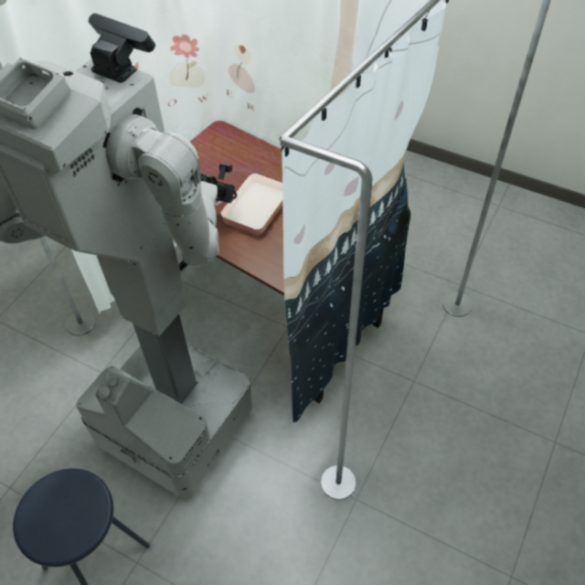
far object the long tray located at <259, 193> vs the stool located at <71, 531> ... the long tray
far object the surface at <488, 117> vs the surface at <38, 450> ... the surface at <488, 117>
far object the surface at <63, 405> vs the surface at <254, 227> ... the surface at <63, 405>
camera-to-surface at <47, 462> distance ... 2.84 meters
